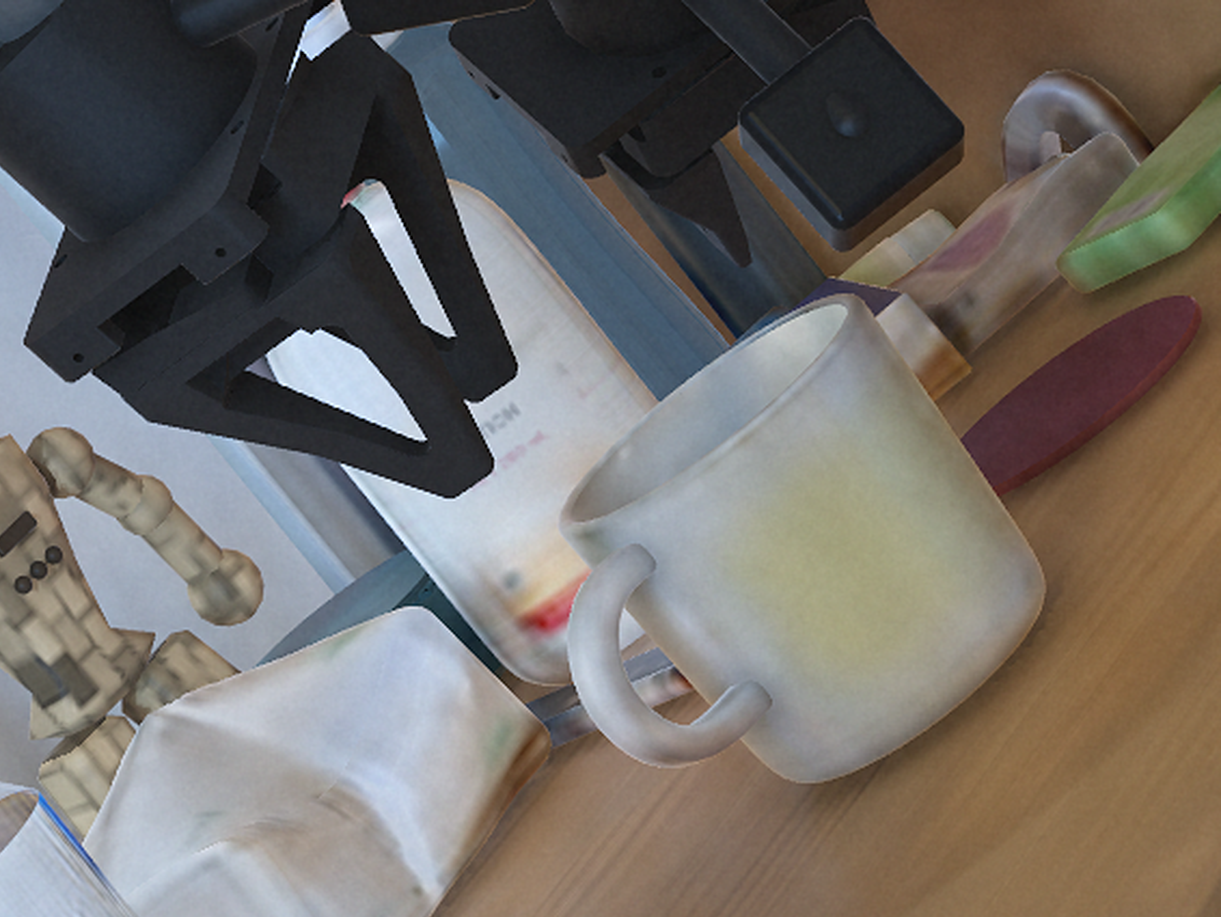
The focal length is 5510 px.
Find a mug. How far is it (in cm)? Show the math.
Position in the image: (762, 546)
Edges: (585, 706), (964, 446)
Size in the image = √((964 - 585)² + (706 - 446)²) = 460 px
True size ≈ 10.8 cm
Depth = focal length × true size / size in the image = 5510 × 10.8 / 460 = 129.4 cm
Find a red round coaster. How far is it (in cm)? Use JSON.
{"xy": [1122, 367], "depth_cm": 138.5}
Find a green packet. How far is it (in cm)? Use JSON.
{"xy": [1155, 190], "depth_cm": 147.6}
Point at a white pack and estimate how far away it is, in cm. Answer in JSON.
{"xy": [296, 812], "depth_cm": 138.6}
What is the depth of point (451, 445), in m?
1.221
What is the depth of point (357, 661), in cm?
143.2
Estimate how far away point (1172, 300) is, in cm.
140.8
